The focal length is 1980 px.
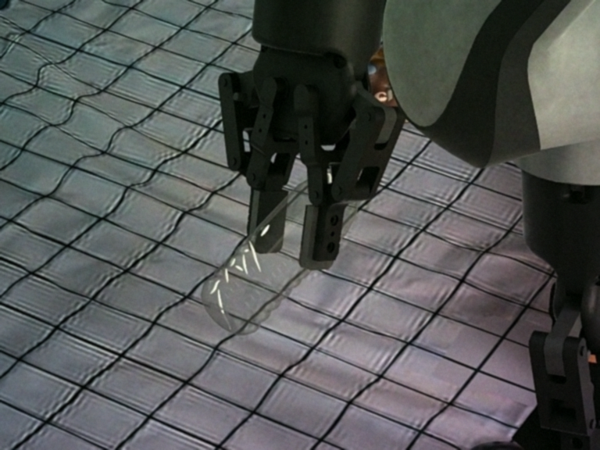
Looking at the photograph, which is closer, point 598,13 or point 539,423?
point 598,13

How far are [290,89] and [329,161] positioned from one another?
0.161 ft

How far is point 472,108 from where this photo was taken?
0.774 m

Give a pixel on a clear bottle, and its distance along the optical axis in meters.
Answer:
(250, 292), 1.125 meters

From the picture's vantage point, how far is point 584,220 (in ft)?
3.040

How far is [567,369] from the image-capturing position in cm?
93.0

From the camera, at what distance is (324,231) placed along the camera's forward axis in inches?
44.62

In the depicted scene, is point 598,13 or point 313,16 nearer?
point 598,13

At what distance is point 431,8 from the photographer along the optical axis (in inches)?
30.43

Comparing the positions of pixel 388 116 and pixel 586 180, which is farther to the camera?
pixel 388 116

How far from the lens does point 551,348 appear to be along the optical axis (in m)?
0.927

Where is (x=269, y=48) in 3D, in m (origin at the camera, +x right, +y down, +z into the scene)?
(-0.018, -0.103, 1.154)

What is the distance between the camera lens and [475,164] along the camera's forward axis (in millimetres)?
808

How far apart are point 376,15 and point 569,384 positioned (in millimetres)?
280

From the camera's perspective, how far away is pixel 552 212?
0.934 metres

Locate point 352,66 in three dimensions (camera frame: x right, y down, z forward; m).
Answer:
(0.030, -0.089, 1.114)

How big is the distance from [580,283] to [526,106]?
0.190m

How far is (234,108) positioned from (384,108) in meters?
0.115
